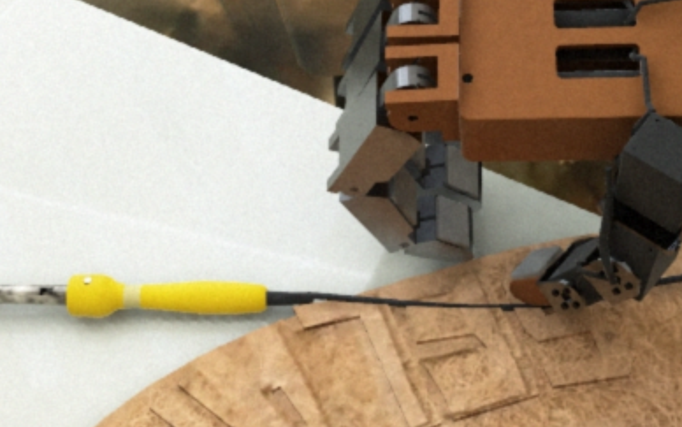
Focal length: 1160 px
Which would the camera see as farther away: the spot at (522, 143) or the yellow wood-burning pen @ (95, 301)? Answer: yellow wood-burning pen @ (95, 301)
From the camera, how far is the spot at (445, 399) (inches)? Answer: 22.5
Could you estimate how far the spot at (607, 86) is from the camera (inches)? Answer: 19.9
How far is the spot at (88, 20) from where the picture was taken (inches)? Answer: 33.7
